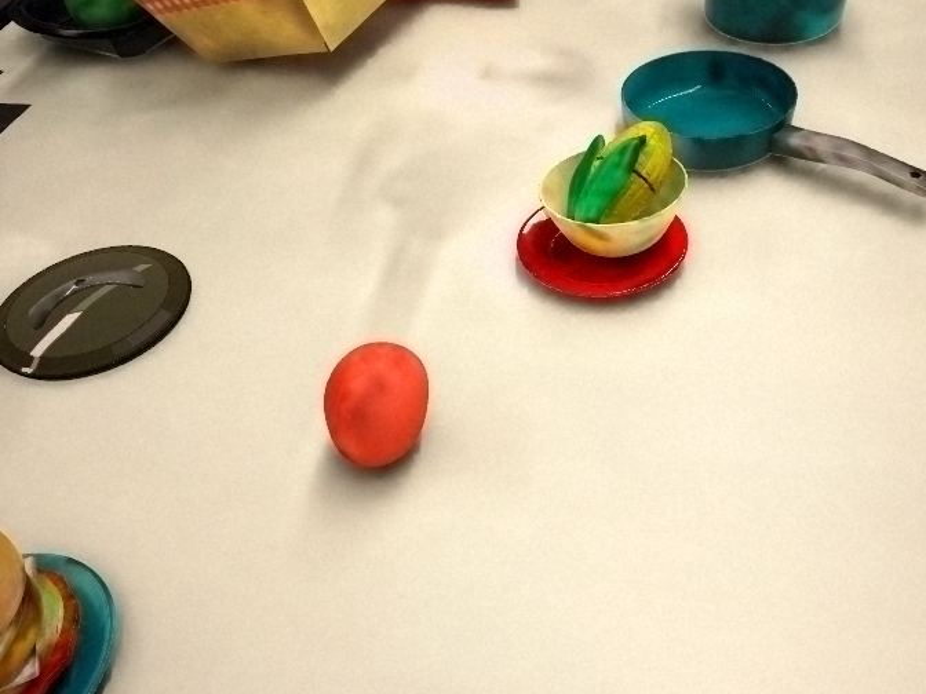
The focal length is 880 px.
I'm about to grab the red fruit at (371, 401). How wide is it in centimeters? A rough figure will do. 5
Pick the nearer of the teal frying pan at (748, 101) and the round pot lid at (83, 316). round pot lid
